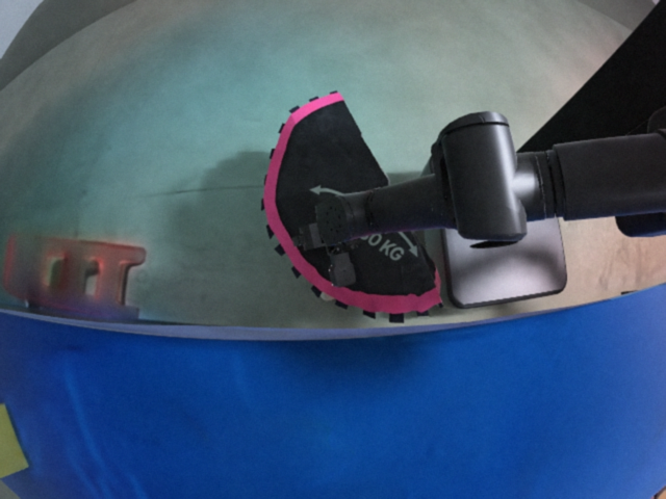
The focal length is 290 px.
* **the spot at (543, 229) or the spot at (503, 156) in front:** The spot at (503, 156).
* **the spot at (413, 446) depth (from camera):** 51.7 centimetres.
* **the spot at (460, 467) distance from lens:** 49.9 centimetres.
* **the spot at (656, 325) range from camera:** 51.2 centimetres.
